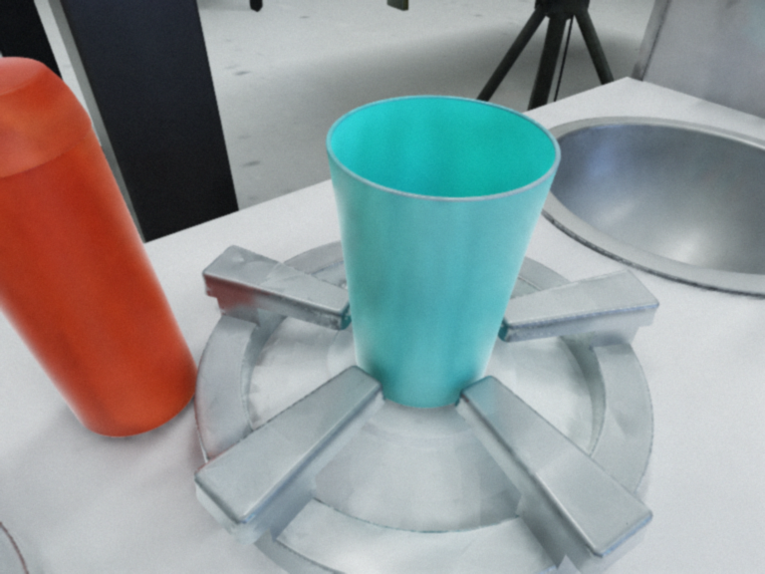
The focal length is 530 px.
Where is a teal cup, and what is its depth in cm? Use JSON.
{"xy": [414, 216], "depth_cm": 9.7}
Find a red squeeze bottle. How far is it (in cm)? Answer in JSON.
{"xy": [73, 216], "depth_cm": 10.8}
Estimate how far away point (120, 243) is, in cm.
12.0
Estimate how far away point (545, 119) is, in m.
0.32
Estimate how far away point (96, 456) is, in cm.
14.4
